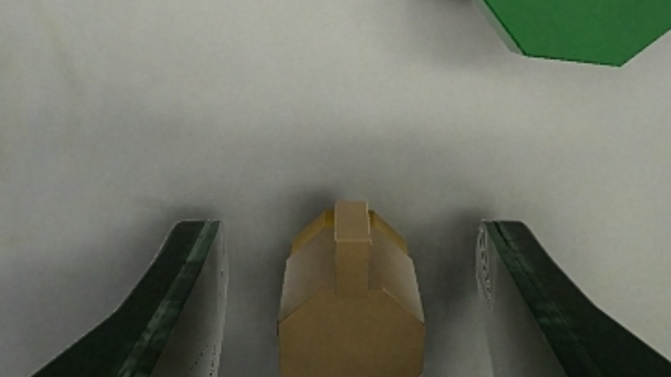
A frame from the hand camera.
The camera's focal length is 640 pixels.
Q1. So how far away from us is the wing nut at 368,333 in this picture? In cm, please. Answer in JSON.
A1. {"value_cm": 9.8}

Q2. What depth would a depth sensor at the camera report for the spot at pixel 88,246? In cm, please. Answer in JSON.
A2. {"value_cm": 12.3}

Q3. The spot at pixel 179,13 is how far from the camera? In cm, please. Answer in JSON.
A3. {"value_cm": 10.4}

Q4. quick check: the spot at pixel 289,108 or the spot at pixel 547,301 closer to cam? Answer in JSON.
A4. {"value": "spot at pixel 547,301"}

